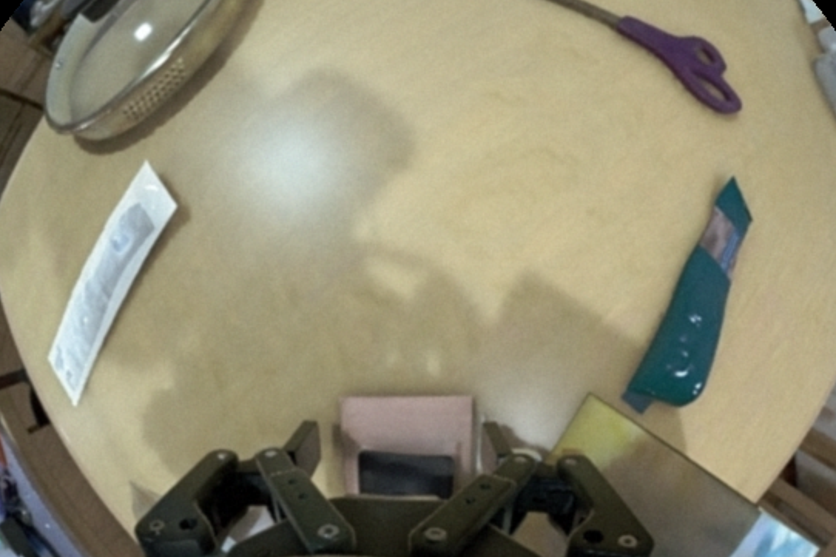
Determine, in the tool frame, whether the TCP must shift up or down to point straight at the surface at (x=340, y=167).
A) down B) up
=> B) up
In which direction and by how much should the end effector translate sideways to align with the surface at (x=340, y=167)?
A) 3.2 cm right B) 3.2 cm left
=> B) 3.2 cm left
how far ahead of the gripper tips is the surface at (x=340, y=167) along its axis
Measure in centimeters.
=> 0.9 cm
